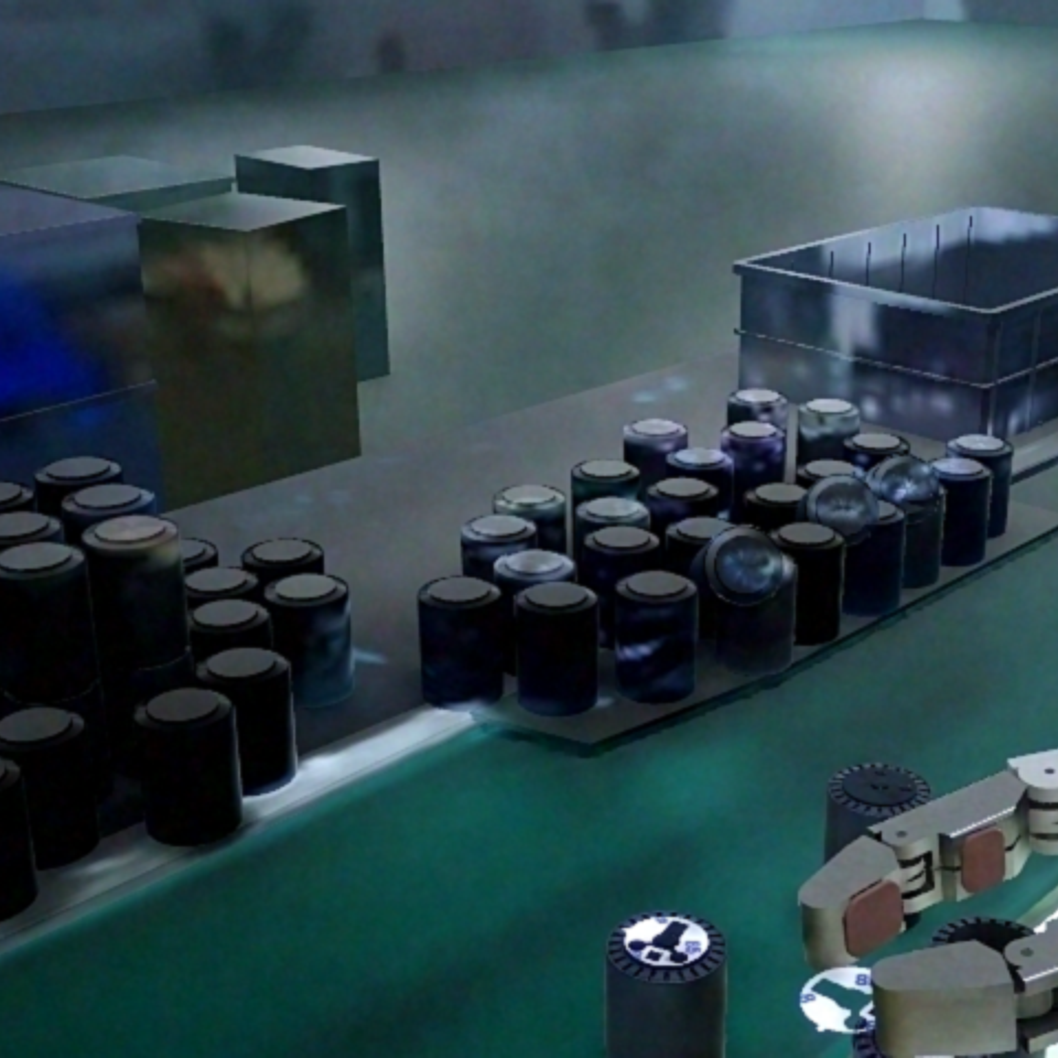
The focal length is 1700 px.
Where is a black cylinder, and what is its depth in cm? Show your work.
Pixel: (25, 618)
Opposite edges: (31, 542), (53, 696)
Size in pixels = sqrt((53 - 31)**2 + (696 - 542)**2) = 156 px
True size ~ 9.7 cm
Depth = focal length * true size / size in pixels = 1700 * 9.7 / 156 = 105.7 cm
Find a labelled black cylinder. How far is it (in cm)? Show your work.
Pixel: (651, 1015)
Opposite edges: (604, 984), (727, 984)
Size in pixels = 727 - 604 = 123 px
True size ~ 6.0 cm
Depth = focal length * true size / size in pixels = 1700 * 6.0 / 123 = 82.9 cm
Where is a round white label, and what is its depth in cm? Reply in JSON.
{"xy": [816, 1012], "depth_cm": 68.9}
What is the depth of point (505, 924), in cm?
99.7
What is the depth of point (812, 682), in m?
1.298
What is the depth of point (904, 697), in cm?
127.5
